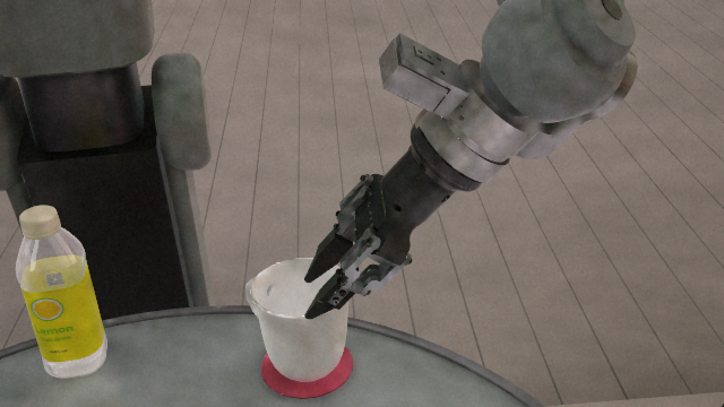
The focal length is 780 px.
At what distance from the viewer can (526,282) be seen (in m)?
2.147

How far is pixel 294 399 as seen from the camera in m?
0.748

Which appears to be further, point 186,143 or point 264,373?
point 186,143

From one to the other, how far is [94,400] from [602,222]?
1.933 m

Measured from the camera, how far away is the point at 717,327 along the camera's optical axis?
1.957 m

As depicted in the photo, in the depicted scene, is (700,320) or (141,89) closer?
(141,89)

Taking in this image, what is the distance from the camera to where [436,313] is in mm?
2039

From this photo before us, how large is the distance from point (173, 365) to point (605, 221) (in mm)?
1873

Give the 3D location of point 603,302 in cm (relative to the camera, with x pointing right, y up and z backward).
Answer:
(63.6, -26.1, -205.8)

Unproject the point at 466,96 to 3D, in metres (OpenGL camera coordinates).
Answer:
(0.072, 0.074, -0.541)

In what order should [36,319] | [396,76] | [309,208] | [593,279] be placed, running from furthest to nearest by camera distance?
1. [309,208]
2. [593,279]
3. [36,319]
4. [396,76]

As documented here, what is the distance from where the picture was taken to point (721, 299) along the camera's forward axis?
2.055 meters

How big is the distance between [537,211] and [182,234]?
166.5 cm

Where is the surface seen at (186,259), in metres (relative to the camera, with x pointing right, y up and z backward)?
(-0.232, -0.074, -1.031)

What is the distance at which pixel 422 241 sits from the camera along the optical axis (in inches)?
92.15

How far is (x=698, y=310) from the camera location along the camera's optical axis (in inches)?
79.43

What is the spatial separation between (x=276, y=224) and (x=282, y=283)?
1.686m

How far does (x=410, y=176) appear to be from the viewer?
1.935 feet

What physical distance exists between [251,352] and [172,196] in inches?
9.91

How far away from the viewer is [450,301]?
208.2 centimetres

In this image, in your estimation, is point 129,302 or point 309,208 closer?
point 129,302

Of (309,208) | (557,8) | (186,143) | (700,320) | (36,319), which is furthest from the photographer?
(309,208)

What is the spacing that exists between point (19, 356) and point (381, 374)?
1.238ft
